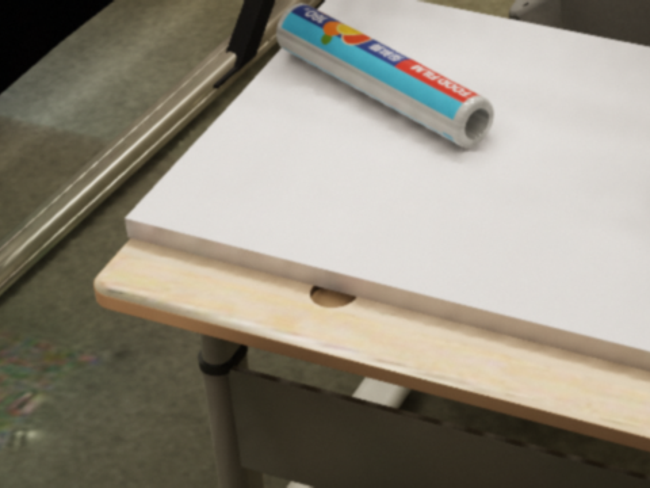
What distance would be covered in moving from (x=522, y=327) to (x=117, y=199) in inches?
54.07

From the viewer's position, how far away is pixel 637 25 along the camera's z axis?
2.998m

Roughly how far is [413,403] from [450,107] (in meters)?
0.726

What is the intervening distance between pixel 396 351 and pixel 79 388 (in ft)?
3.285

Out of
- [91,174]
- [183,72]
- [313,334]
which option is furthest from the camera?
[183,72]

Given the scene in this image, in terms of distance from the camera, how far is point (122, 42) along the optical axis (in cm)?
401.9

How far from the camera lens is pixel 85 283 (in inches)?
137.98

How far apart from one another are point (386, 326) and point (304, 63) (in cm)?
46.2

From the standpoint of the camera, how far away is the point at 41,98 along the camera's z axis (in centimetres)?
390.6

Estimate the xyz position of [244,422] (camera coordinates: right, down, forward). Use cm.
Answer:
(-9.2, 20.2, 276.6)

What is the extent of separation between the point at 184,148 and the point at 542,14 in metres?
0.717

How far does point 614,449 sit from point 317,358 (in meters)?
0.815

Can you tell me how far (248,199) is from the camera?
2588mm

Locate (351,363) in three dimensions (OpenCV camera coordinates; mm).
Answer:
(26, 118, 2407)

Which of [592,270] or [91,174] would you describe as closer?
[592,270]

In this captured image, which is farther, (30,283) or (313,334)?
(30,283)

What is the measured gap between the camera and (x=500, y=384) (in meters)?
2.356

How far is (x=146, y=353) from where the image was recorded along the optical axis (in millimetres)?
3368

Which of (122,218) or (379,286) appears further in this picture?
(122,218)

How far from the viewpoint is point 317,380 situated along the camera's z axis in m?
3.290

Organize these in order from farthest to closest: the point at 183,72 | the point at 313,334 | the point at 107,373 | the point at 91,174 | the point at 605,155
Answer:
the point at 183,72
the point at 91,174
the point at 107,373
the point at 605,155
the point at 313,334

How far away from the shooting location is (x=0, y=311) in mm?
3471

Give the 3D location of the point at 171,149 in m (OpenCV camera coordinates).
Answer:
(-0.237, -0.145, 3.758)
